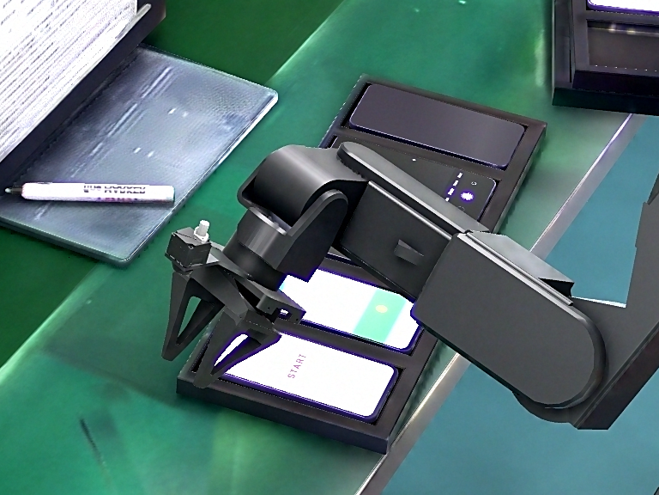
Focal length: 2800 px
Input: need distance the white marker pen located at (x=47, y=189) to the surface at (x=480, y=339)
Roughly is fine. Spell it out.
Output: fifty-eight centimetres
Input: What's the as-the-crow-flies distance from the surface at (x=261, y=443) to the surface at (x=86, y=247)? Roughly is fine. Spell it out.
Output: twenty-nine centimetres
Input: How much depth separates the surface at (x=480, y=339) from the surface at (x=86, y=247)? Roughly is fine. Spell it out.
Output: thirty-seven centimetres
